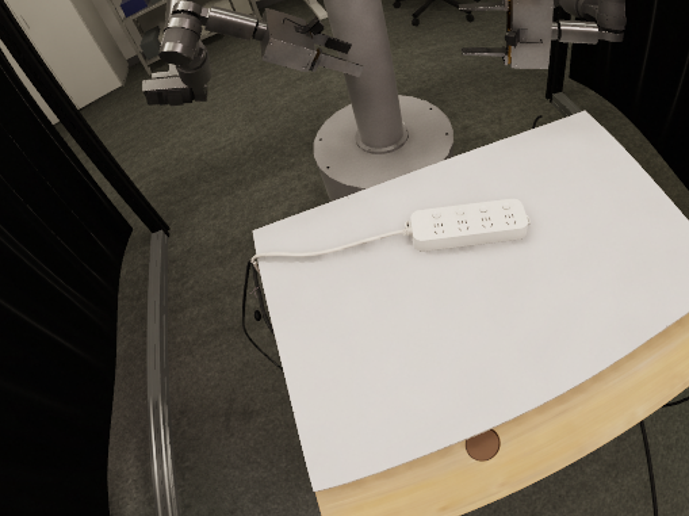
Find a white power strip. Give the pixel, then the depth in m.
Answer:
[510,213], 0.677 m

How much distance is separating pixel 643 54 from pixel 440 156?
3.500 feet

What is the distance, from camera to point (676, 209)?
24.86 inches

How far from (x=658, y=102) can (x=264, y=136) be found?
1885 millimetres

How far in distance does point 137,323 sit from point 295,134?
116.3 centimetres

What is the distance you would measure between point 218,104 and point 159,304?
4.559 ft

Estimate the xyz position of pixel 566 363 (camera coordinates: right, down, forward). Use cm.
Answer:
(33.1, 15.8, 54.7)

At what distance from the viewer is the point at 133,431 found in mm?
1293

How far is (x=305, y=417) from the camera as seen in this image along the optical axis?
58.9 centimetres

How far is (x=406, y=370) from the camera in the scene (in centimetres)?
60.1

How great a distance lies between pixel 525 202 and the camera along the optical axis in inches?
28.35

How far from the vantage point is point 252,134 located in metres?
2.078

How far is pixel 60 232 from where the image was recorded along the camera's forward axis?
4.276 ft

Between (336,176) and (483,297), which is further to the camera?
(336,176)

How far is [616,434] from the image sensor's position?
0.486 metres

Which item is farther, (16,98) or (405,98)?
(405,98)

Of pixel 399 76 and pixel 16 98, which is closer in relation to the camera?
pixel 16 98

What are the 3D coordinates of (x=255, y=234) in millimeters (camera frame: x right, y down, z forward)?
(-176, -45, 805)
